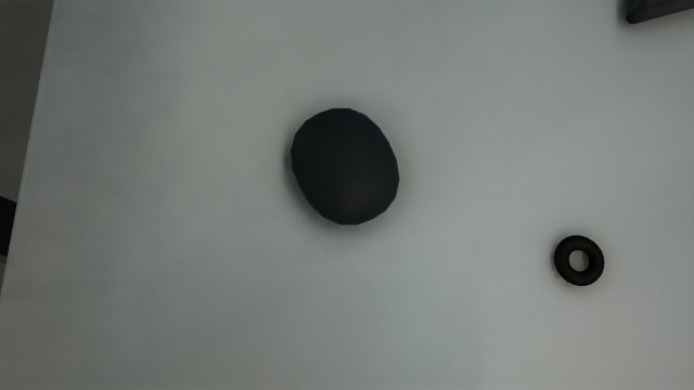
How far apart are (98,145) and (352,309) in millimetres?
157

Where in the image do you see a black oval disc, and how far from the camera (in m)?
[362, 157], 0.278 m

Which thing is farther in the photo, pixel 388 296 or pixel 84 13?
pixel 84 13

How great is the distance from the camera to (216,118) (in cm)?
31.3

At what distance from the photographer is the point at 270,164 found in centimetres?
30.7

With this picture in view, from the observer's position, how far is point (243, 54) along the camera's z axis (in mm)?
321

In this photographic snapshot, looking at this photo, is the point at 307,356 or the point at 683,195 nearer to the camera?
the point at 307,356

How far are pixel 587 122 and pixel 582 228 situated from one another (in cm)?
5.7

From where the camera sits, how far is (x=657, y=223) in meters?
0.303

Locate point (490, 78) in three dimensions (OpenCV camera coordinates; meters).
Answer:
(0.078, -0.063, 0.320)

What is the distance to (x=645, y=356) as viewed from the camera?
28.8 cm

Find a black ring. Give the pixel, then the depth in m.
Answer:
(578,242), 0.293 m

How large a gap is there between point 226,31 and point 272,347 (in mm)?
170

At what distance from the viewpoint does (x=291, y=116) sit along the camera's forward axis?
1.028 ft

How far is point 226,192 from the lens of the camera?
304 mm

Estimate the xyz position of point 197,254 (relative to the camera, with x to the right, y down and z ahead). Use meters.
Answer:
(-0.075, 0.030, 0.296)

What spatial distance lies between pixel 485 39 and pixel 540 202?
0.309 feet

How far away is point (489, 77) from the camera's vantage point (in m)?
0.320
